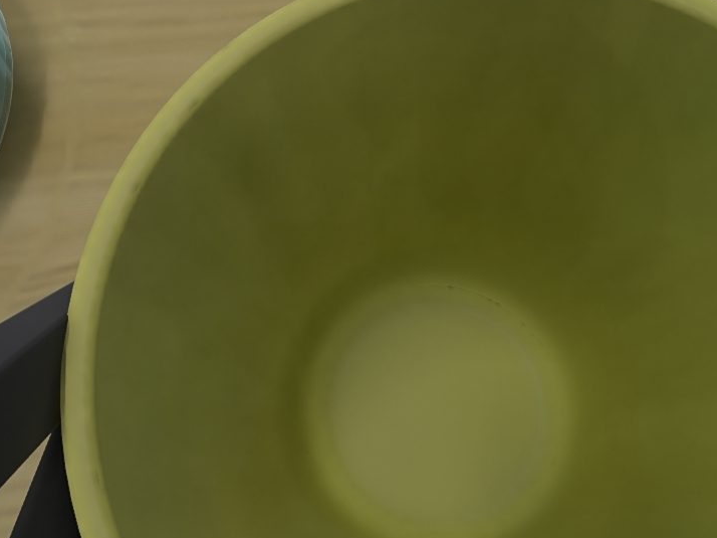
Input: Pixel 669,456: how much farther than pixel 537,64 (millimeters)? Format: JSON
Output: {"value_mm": 24}
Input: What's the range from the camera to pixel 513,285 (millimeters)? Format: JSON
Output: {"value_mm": 155}
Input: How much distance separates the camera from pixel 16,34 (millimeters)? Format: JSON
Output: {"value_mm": 269}
